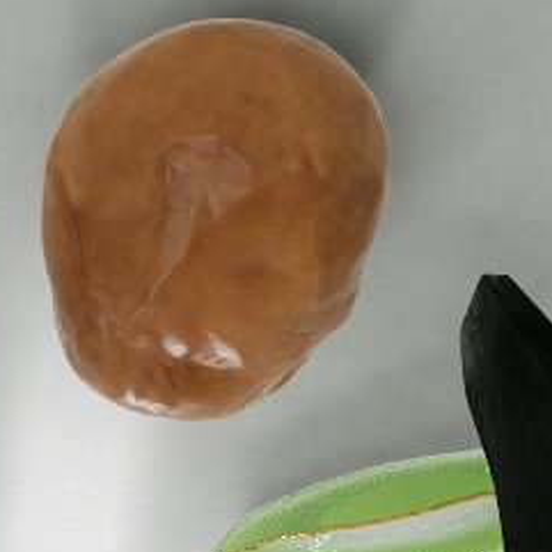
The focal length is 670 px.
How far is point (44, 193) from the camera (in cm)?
12.3
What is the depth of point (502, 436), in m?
0.11
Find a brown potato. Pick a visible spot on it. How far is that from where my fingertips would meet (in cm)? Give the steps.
Where the fingertips would meet: at (219, 316), depth ≈ 13.2 cm
Brown potato: at (266, 152), depth ≈ 9.6 cm
Ahead = object depth − fingertip depth = 9.6 − 13.2 = -3.6 cm
Right of the fingertips ≈ 0.5 cm
Down from the fingertips ≈ -3.0 cm
Distance = √(ahead² + right² + down²) = √((-3.6)² + 0.5² + (-3.0)²) = 4.7 cm
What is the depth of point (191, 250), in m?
0.10
